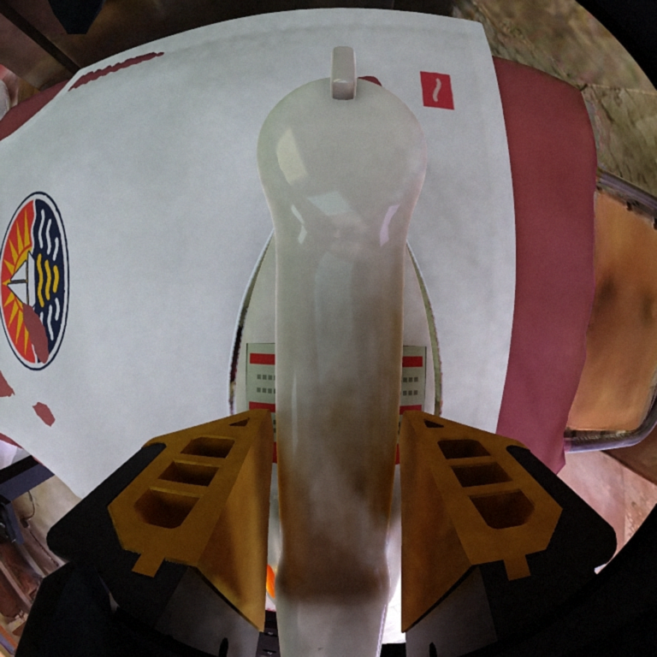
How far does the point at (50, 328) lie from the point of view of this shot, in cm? 25.3 cm
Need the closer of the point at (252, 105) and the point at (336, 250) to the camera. The point at (336, 250)
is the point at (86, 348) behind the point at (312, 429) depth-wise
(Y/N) Y
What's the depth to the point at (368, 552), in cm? 7.5 cm
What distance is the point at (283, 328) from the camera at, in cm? 7.5 cm
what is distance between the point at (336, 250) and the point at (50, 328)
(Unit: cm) 33.2 cm
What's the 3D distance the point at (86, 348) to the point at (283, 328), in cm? 27.2 cm
